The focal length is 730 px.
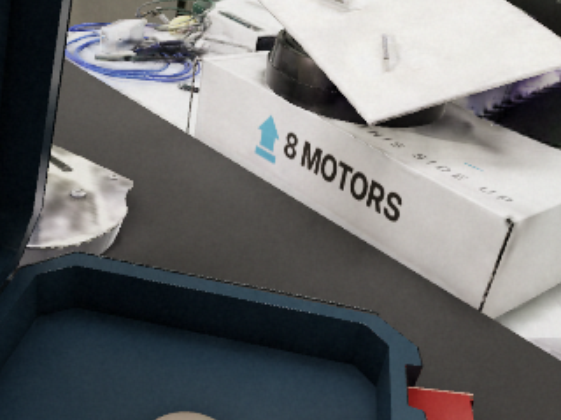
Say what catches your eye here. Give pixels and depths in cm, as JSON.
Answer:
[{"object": "white flat panel", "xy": [400, 58], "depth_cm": 70.2}, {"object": "blue coiled cable", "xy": [123, 72], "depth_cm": 107.3}]

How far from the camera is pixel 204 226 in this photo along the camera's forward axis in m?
0.68

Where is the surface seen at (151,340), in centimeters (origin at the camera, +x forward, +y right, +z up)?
(50.5, -9.1, -9.2)

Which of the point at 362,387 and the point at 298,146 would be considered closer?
the point at 362,387

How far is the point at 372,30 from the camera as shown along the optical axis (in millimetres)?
749

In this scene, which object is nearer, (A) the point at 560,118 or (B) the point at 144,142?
(A) the point at 560,118

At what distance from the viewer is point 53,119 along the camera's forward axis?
47.5 centimetres

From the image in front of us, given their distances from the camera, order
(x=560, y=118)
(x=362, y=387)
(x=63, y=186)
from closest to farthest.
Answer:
(x=362, y=387) → (x=63, y=186) → (x=560, y=118)

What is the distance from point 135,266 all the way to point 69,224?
0.12m

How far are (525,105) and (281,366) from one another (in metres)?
0.43

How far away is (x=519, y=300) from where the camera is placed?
2.271 feet

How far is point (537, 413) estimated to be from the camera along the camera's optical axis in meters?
0.52

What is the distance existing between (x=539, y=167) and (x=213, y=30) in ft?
2.48

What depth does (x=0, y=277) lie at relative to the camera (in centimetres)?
46.1

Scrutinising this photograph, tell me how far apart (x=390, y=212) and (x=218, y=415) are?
1.002ft

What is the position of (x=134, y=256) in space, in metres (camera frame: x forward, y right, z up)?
(0.616, -0.125, -0.040)

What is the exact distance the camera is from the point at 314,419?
46.3 cm

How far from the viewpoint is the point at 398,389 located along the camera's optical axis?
0.45 m
